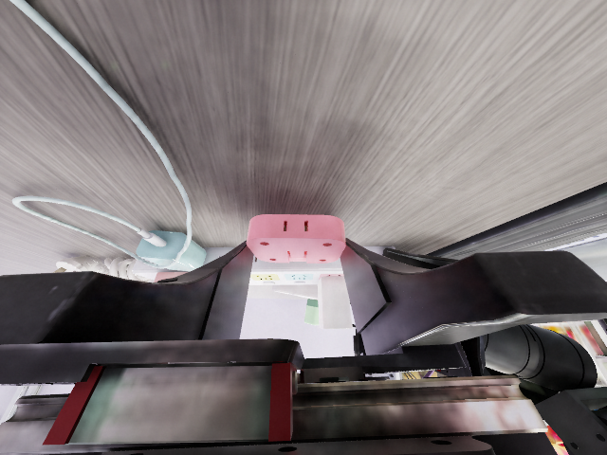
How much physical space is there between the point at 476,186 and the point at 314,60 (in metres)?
0.133

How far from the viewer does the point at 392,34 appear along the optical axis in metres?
0.062

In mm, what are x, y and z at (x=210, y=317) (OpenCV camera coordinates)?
(-38, 37, 78)

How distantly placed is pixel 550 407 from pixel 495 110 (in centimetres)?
25.6

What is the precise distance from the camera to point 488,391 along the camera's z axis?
3.0cm

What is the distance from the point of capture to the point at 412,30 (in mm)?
61

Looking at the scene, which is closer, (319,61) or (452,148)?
(319,61)

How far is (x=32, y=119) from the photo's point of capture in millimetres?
86

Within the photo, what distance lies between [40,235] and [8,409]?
0.614 metres

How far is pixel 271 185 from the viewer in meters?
0.127

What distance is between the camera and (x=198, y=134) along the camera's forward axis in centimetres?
9.3

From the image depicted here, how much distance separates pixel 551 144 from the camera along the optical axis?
100 millimetres

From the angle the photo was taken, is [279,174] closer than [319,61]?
No

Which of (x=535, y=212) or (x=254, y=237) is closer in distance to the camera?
(x=254, y=237)

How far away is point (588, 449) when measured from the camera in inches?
5.66

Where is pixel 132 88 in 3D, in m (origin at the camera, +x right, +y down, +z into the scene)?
(-0.068, -0.055, 0.075)

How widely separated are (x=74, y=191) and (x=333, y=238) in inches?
7.11
